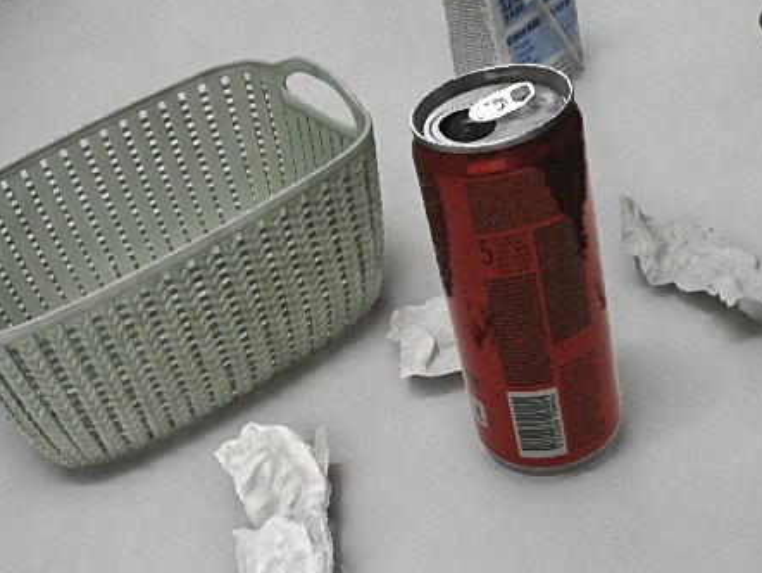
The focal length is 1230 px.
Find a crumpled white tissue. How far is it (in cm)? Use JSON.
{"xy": [266, 456], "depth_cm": 49.1}
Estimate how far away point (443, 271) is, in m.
0.44
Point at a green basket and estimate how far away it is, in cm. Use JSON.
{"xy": [143, 323], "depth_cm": 50.9}
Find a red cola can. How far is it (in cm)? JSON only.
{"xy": [512, 309], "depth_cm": 42.5}
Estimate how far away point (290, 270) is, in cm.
53.2
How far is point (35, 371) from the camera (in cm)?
50.5
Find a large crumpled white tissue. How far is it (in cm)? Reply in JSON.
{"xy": [740, 275], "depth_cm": 50.9}
